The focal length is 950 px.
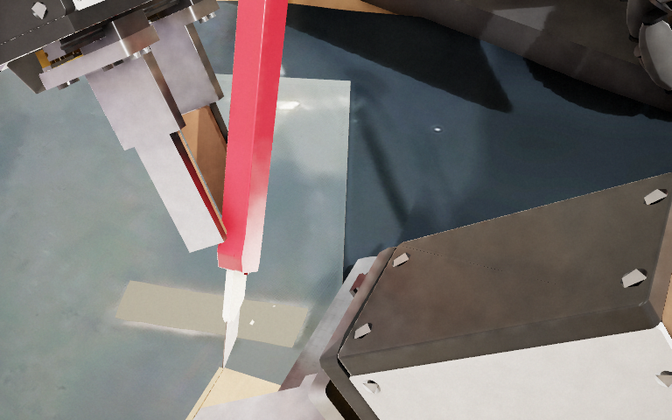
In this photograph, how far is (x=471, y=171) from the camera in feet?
1.74

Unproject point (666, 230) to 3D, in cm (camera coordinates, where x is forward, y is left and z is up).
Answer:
(19.1, -6.7, -0.4)

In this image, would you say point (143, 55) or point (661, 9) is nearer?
point (143, 55)

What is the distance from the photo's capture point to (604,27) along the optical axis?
61.0cm

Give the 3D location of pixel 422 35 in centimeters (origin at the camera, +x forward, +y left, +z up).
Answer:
(63.5, -5.8, 11.7)

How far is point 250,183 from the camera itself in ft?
1.20

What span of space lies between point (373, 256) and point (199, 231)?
0.12m

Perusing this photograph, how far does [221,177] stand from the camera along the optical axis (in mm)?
398

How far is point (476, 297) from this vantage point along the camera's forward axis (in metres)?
0.21

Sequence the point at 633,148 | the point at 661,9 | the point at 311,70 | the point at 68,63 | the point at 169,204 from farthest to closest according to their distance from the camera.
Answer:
1. the point at 311,70
2. the point at 633,148
3. the point at 661,9
4. the point at 169,204
5. the point at 68,63

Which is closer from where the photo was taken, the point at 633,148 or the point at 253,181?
the point at 253,181

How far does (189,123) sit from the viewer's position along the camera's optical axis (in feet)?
1.29

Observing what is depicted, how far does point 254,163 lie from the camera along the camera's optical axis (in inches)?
14.35

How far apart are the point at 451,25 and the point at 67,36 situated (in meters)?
0.38

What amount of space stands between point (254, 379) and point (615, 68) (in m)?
0.32

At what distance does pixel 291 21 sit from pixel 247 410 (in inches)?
15.51

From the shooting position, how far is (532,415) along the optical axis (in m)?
0.21
